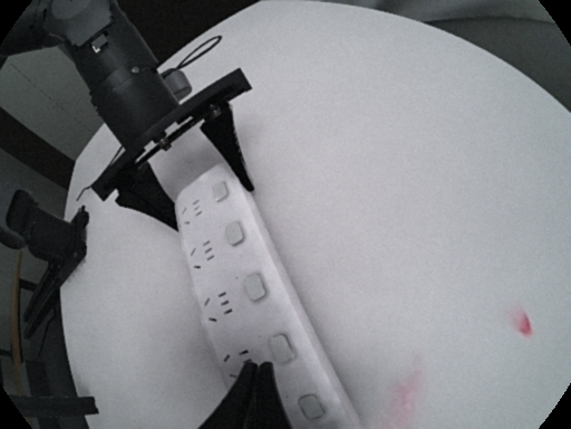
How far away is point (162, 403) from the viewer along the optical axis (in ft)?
0.496

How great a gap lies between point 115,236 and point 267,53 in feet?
1.233

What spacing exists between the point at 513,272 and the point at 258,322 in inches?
7.35

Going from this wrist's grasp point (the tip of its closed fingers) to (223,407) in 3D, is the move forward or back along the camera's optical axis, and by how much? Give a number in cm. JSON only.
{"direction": "back", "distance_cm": 3.2}

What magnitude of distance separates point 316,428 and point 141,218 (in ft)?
0.955

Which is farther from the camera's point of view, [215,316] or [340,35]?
[340,35]

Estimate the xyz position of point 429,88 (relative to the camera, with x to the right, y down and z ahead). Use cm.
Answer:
(15.5, -13.4, 18.5)

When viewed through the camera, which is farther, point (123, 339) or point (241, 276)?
point (123, 339)

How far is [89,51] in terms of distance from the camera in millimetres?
85

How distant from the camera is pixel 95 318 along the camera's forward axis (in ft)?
0.748

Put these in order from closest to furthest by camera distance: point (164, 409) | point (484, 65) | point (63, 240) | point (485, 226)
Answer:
point (485, 226)
point (164, 409)
point (484, 65)
point (63, 240)

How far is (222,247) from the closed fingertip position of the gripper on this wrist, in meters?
0.094

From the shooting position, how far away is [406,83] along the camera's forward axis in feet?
0.647

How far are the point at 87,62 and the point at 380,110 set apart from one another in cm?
25.3

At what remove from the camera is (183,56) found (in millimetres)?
495

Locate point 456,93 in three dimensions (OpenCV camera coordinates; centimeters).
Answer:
(18.3, -12.9, 17.1)

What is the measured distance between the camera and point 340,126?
0.202 metres

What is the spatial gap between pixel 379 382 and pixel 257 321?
93 mm

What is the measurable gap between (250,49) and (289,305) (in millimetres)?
426

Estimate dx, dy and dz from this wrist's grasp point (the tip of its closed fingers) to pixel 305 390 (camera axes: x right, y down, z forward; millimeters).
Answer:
(23, 27, 16)

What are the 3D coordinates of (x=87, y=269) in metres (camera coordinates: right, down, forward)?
(-0.335, 0.093, 0.276)

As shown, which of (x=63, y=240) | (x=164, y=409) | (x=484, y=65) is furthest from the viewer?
(x=63, y=240)

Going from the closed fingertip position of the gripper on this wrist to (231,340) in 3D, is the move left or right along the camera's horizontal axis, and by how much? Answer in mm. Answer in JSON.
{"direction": "left", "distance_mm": 23}

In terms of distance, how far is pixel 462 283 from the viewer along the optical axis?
0.389ft

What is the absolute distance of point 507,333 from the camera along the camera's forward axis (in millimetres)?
89

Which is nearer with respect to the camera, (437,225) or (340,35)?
(437,225)

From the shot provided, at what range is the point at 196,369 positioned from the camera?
0.157 metres
